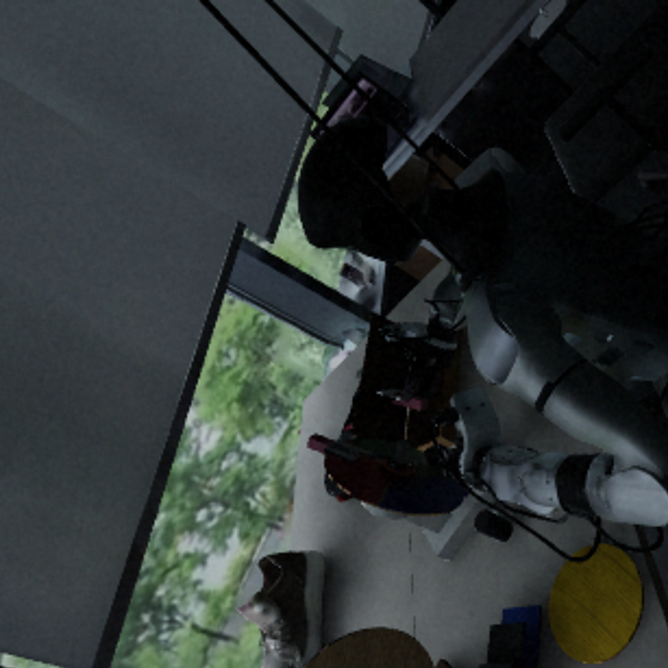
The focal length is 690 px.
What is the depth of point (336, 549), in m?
1.30
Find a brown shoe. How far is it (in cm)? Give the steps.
Pixel: (303, 634)
Edges: (250, 622), (323, 624)
Apparent span = sqrt((323 - 250)**2 + (624 - 622)**2) = 73 px
Physical span ~ 12.7 cm
Distance = focal length * physical span / apparent span = 690 * 12.7 / 73 = 120.0 cm
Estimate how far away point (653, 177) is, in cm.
218.7
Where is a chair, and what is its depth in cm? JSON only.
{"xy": [605, 120], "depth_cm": 183.1}
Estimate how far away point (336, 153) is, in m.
0.66
